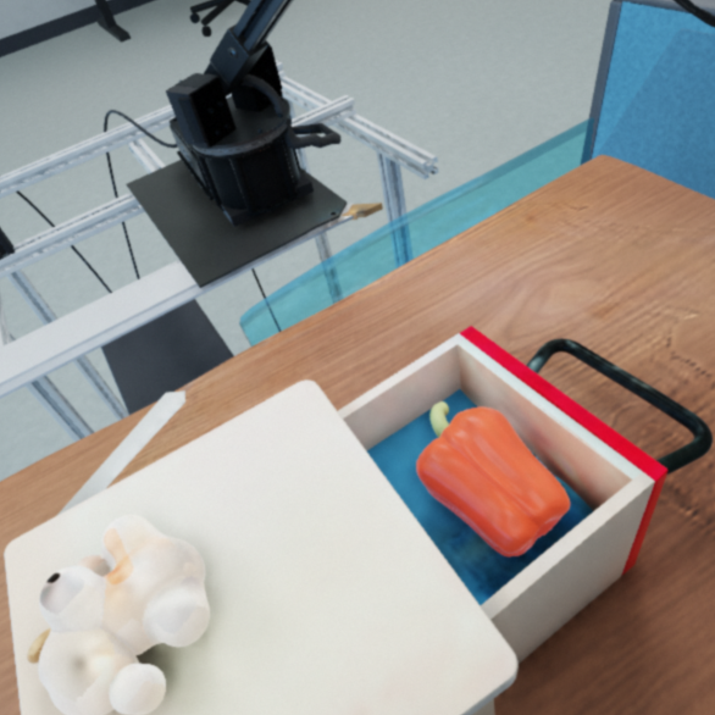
<question>From the surface at (320,214), how far is the drawer @ (559,592) (inches)?</question>
<answer>16.0in.</answer>
<question>What is the distance between the surface at (188,233) and the bell pepper @ (499,482), measured point to point (inches)?</question>
<answer>17.3in.</answer>
<question>For this photo, is the surface at (471,649) or the drawer @ (559,592) closer to the camera?</question>
<answer>The surface at (471,649).</answer>
<question>In this picture, how far from the camera is the surface at (405,416) (inches)?</question>
<answer>12.2in.</answer>
<question>Find the depth of the bell pepper @ (499,482). Use inches.</question>
<answer>9.4in.</answer>
